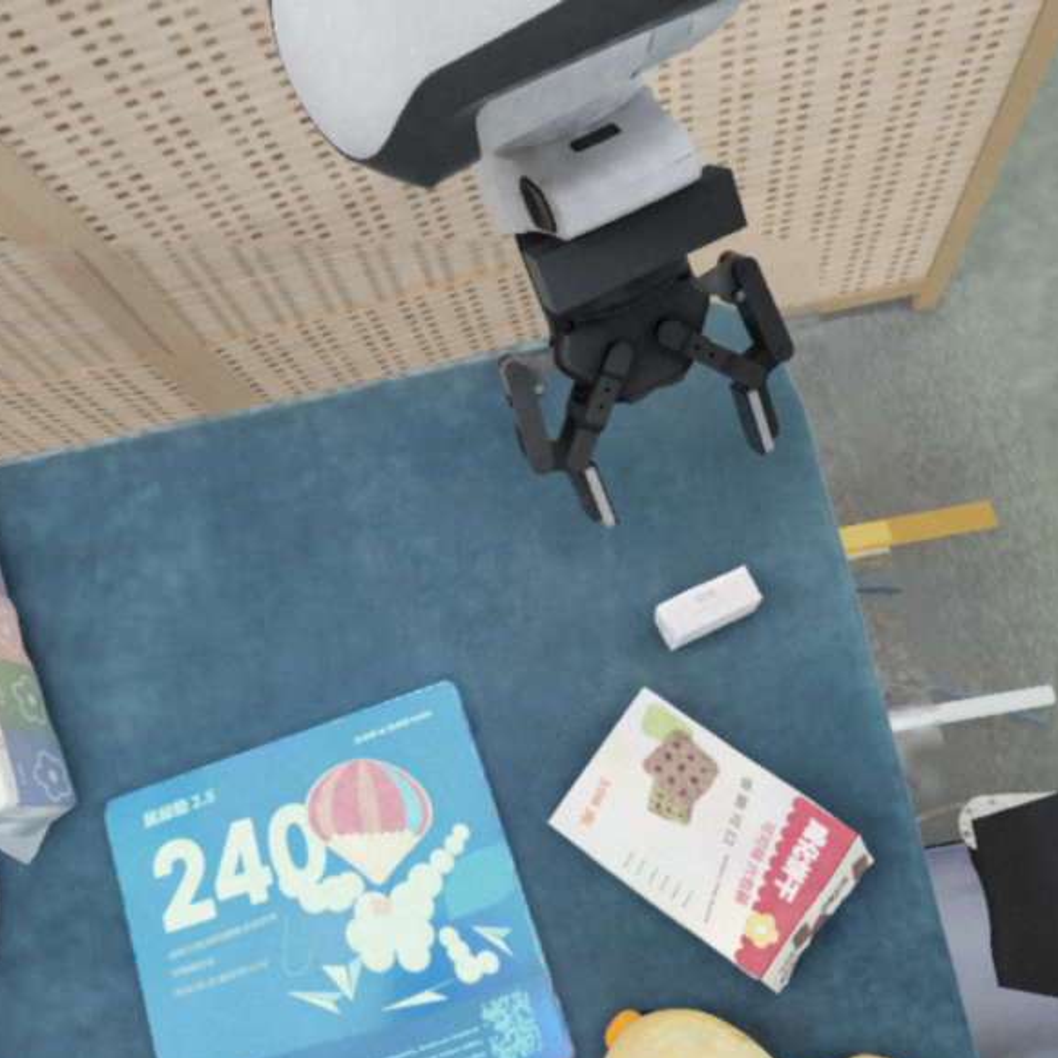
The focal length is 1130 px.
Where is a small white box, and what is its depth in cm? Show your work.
Position in the image: (684, 621)
Endpoints: (660, 630), (753, 583)
Span in pixels = sqrt((753 - 660)^2 + (630 - 583)^2) = 104 px
Physical span ≈ 6.5 cm
Distance from the camera = focal length * physical span / span in pixels = 1130 * 6.5 / 104 = 70.6 cm
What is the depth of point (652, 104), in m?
0.479
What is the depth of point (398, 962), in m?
0.691
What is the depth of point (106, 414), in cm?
145.0
